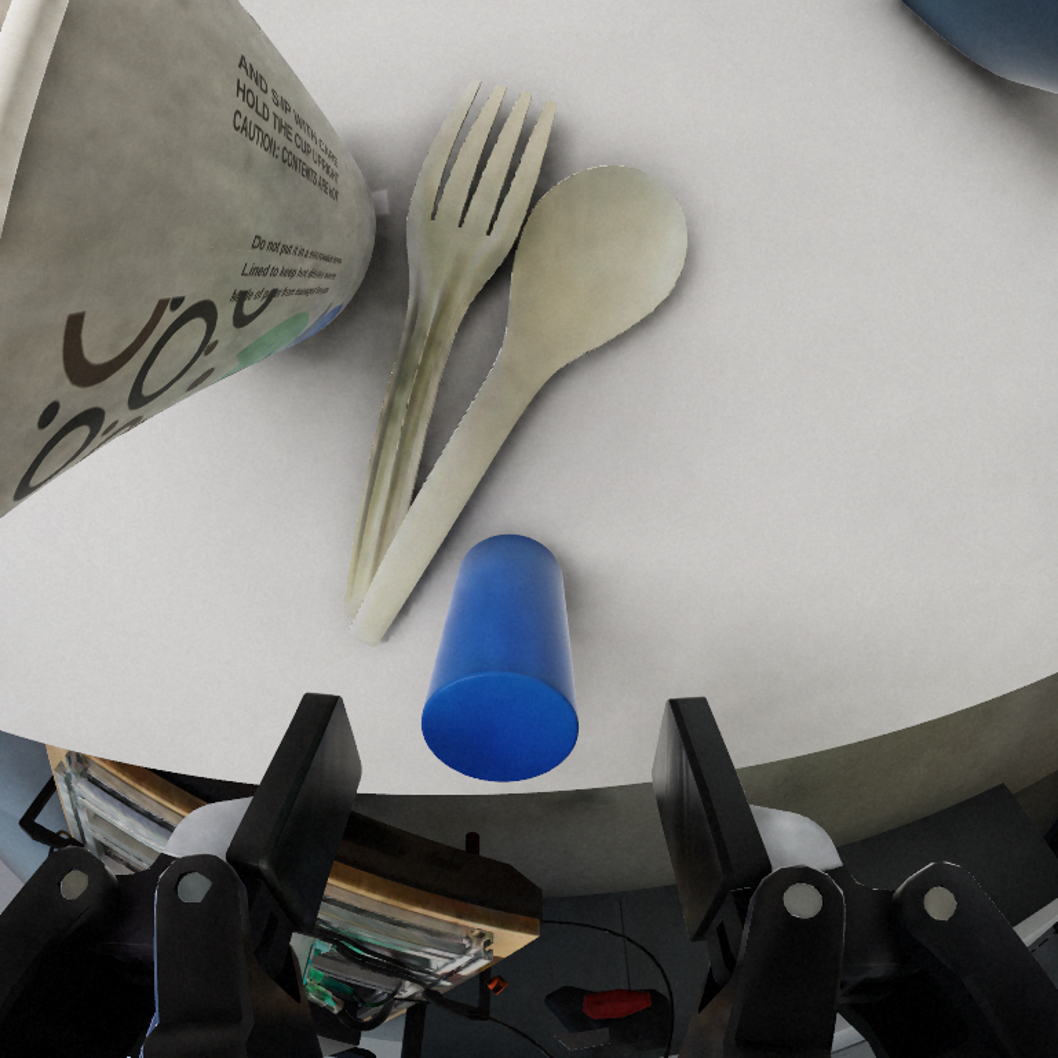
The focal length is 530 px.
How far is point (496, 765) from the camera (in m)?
0.097
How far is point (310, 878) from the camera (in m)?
0.063
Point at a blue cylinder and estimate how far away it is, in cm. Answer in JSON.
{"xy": [517, 715], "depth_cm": 9.1}
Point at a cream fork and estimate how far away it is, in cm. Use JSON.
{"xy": [444, 284], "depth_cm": 11.0}
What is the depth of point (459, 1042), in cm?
115.5
